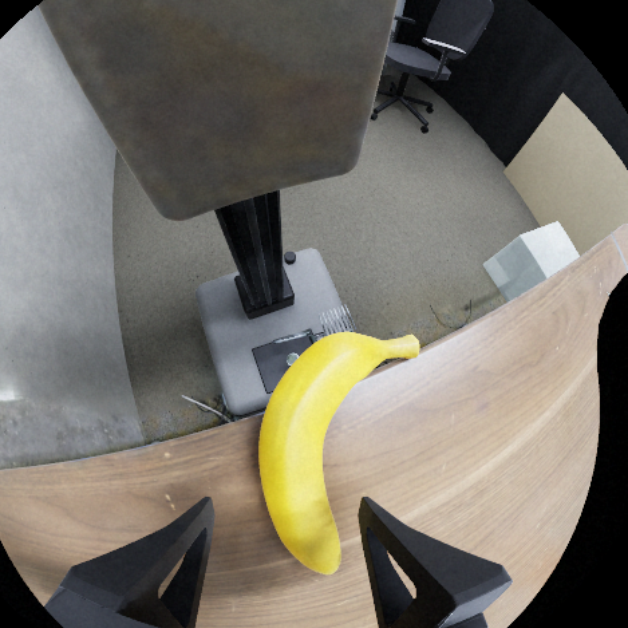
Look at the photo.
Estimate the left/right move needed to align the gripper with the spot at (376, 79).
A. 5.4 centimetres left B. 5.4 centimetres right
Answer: B
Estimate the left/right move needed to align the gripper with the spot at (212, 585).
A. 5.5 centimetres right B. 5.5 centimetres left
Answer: B
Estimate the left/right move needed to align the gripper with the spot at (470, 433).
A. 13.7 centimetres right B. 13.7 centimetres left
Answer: A
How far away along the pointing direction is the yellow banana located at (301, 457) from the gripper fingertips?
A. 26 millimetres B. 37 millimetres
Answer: A
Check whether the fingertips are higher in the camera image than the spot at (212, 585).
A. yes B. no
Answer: A
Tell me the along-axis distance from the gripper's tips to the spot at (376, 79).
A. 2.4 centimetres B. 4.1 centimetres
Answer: B
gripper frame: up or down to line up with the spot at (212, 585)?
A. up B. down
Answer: B
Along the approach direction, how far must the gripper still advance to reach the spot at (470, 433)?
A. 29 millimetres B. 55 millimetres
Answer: B
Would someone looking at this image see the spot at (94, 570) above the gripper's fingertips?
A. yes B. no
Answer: B
